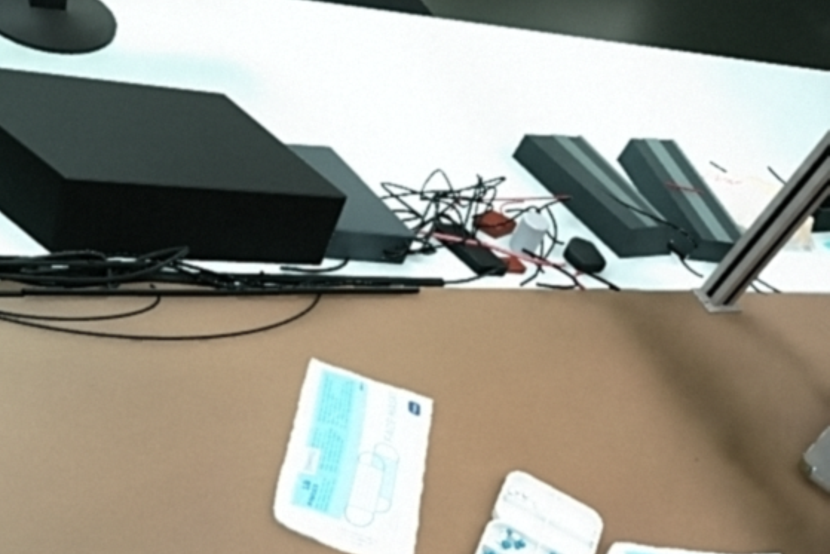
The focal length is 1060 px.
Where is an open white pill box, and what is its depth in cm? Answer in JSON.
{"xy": [529, 539], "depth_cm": 110.4}
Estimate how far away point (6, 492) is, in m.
0.960
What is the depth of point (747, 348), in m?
1.518
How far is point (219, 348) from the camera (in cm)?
117.4
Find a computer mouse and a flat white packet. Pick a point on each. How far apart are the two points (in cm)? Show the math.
Computer mouse: at (573, 251), depth ≈ 151.2 cm
Flat white packet: at (346, 462), depth ≈ 110.0 cm
Offset across the image ≈ 42.2 cm
Depth offset = 151.2 − 110.0 = 41.2 cm
Distance = √(offset across the image² + depth offset²) = √(42.2² + 41.2²) = 59.0 cm
